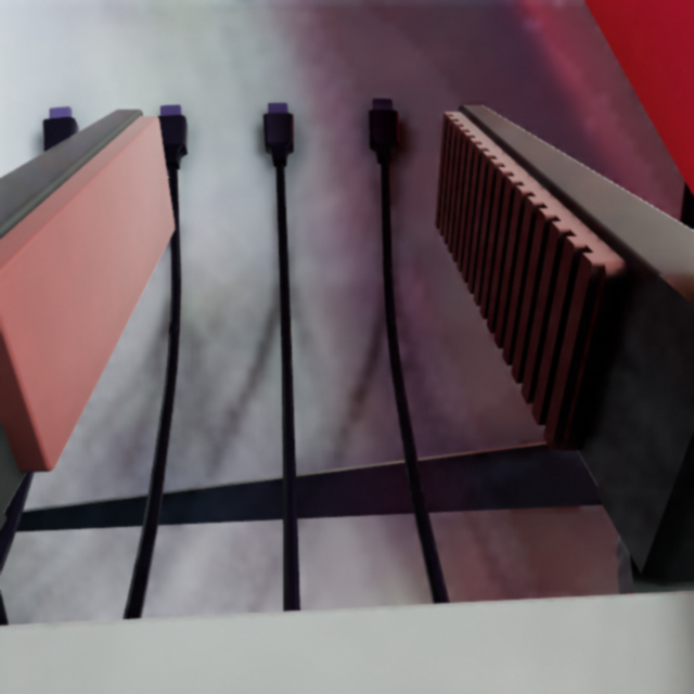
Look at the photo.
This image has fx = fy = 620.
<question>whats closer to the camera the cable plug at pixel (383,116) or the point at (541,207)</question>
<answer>The point at (541,207).</answer>
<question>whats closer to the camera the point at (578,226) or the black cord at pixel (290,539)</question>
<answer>The point at (578,226).</answer>
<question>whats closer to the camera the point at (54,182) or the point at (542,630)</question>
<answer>The point at (542,630).</answer>
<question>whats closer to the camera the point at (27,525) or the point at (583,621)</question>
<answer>The point at (583,621).</answer>
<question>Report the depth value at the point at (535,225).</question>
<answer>0.069 m.</answer>
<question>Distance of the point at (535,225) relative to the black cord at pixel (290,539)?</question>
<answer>0.074 m.</answer>
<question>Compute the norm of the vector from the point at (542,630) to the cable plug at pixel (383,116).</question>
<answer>0.202 m.</answer>
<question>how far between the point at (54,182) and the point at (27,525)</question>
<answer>0.118 m.</answer>
